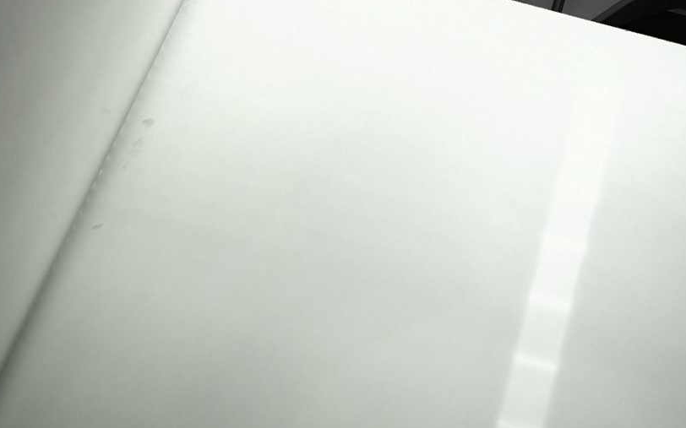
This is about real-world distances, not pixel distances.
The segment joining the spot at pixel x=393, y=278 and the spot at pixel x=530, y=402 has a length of 6.0 centimeters.
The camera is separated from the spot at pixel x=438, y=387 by 50.8 centimeters.
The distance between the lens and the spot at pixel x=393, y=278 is 53.3 centimeters.
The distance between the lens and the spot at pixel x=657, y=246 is 55.4 centimeters.
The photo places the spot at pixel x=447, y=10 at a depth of 61.8 centimeters.
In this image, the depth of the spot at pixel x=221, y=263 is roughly 52.9 centimeters.
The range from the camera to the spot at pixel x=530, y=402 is 50.8 centimeters.
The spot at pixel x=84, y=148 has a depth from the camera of 52.2 centimeters.
